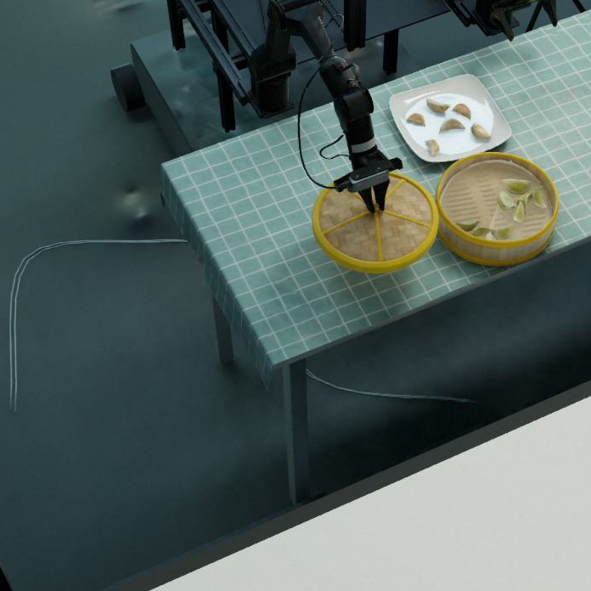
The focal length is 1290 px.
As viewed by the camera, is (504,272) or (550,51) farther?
(550,51)

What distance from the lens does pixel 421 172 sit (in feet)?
9.391

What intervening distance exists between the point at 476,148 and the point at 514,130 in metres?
0.106

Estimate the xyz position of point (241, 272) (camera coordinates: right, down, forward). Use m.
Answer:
(-0.113, -0.049, 2.710)

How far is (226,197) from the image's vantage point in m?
2.832

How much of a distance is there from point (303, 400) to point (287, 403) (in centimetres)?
4.2

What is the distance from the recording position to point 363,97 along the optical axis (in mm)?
2484

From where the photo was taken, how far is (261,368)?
2.647 meters

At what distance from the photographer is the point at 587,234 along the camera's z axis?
2744mm

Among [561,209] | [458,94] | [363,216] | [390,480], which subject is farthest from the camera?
[390,480]

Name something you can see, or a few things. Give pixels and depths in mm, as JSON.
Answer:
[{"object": "yellow rimmed steamer basket", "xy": [477, 255], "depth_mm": 2692}]

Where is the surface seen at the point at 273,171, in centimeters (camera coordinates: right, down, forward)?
(-4.8, -27.5, 287.3)

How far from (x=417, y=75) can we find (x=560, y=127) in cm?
36.0

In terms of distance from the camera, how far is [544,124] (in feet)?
9.636

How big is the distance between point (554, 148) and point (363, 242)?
0.581m

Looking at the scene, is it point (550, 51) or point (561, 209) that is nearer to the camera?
point (561, 209)

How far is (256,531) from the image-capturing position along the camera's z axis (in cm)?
311.4

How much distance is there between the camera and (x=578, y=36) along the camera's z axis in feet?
10.189
